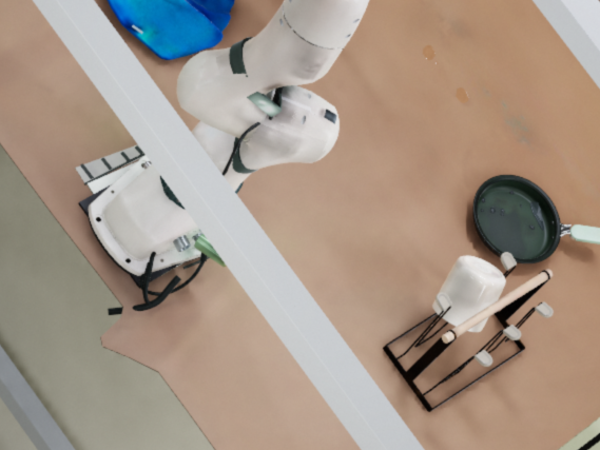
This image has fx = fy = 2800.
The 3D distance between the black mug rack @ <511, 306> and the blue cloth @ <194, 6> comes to 0.72 metres.
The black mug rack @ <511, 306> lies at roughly 4.58 metres from the camera.
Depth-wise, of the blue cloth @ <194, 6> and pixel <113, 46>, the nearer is pixel <113, 46>.
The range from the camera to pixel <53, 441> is 4.88 metres.
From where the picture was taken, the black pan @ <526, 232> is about 4.72 metres away.
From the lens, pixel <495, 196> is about 4.73 metres away.
